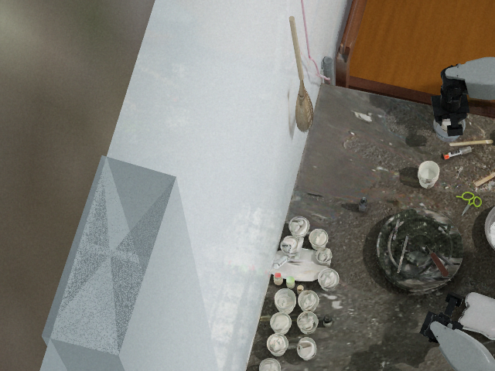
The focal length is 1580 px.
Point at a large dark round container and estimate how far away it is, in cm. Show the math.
Position in the image: (408, 270)
Edge pixels: (375, 250), (463, 250)
Size in the image = 463 - 375 = 88 px
True size ≈ 24.6 cm
Distance = focal length × true size / size in the image = 1580 × 24.6 / 88 = 441.7 cm
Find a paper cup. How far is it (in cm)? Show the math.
Position in the image: (311, 320)
Edge pixels: (307, 311), (307, 333)
Size in the image = 333 - 311 = 22 px
True size ≈ 6.3 cm
Distance = focal length × true size / size in the image = 1580 × 6.3 / 22 = 452.5 cm
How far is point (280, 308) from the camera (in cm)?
442.4
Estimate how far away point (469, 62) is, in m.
4.38
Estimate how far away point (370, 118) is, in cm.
468.0
